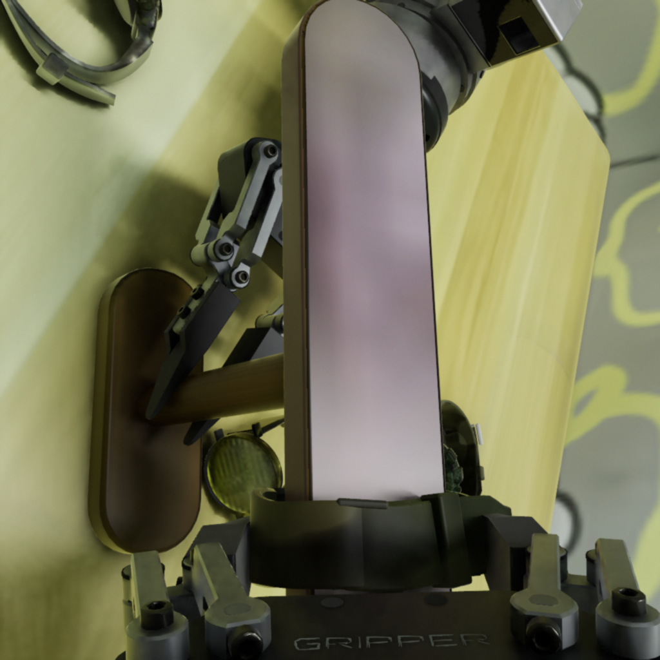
What depth does the camera see the dark watch @ [244, 450] at (m)?
Answer: ~0.312 m.
The spot at [544, 613] and the spot at [432, 57]: which one is nearer to the camera?
Answer: The spot at [544, 613].
Guess how far the spot at [193, 107] is from the lens. (Unit: m)
Answer: ~0.361 m.
Guess how far the spot at [153, 118] is from the lens. (Unit: m)
Answer: ~0.342 m.
Which is closer to where the photo was taken from, the spot at [271, 550] or the spot at [433, 86]?
Answer: The spot at [271, 550].
How far does the camera sit from the spot at [650, 654] (m)?
Answer: ~0.107 m.
In the actual world, the dark watch @ [244, 450] is how far from the spot at [544, 613] (m)?
Answer: ~0.215 m.
